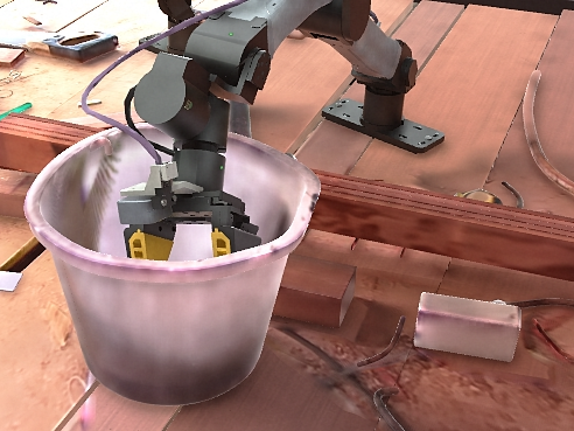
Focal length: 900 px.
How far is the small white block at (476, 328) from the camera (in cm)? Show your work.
Real size ≈ 10.7 cm
Endpoints: (416, 318), (518, 335)
Size in the image = √((518 - 416)² + (335 - 318)²) = 103 px
Distance = focal length · real size / size in the image = 900 · 10.7 / 103 = 93.5 cm
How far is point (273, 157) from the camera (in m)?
0.973
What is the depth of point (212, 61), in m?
0.930
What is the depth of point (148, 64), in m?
1.692
